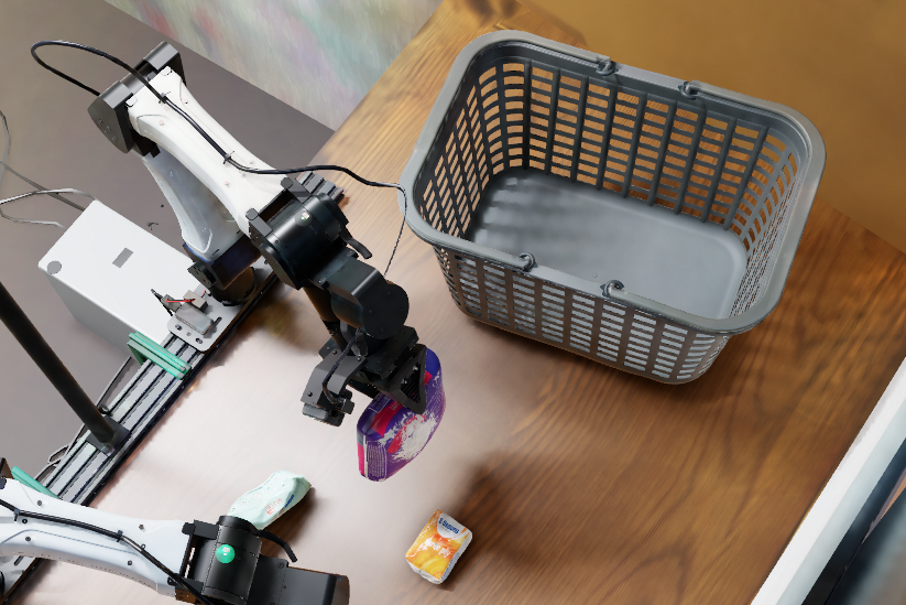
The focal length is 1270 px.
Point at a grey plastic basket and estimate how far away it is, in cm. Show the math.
Location: (585, 290)
Endpoints: (416, 141), (791, 267)
Span in the image = √((791 − 416)² + (267 − 141)²) = 396 px
Actual span ≈ 44.0 cm
Distance = focal length × actual span ÷ span in the image = 1270 × 44.0 ÷ 396 = 141.1 cm
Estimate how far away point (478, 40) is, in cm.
150.8
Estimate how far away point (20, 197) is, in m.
2.672
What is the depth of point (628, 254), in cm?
166.6
